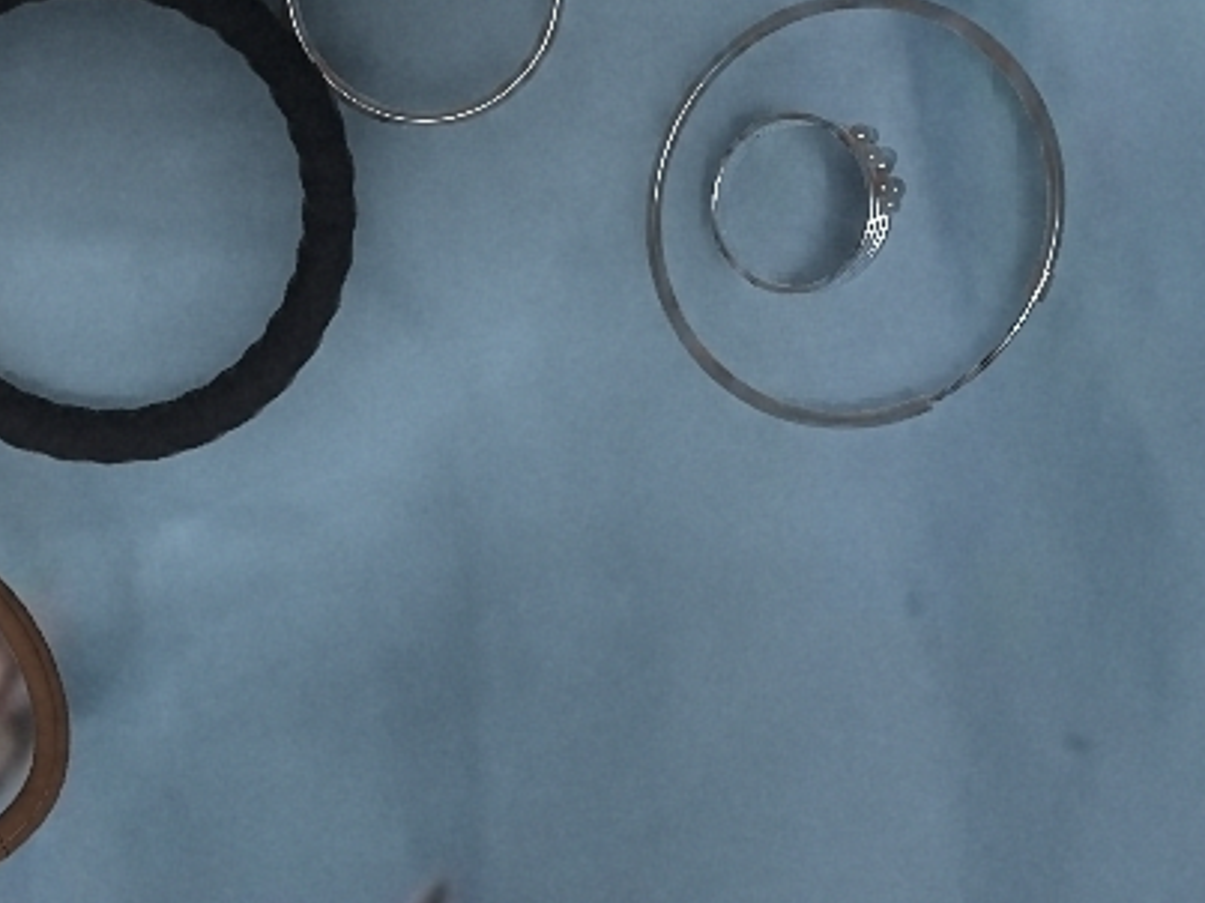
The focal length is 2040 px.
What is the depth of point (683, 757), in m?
0.21
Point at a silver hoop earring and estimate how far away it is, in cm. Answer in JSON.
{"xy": [722, 61], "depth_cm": 21.9}
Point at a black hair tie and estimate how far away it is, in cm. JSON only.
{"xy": [82, 441], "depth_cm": 21.8}
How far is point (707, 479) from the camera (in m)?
0.22
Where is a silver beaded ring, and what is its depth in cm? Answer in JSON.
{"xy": [856, 142], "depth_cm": 21.2}
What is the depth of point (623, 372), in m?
0.23
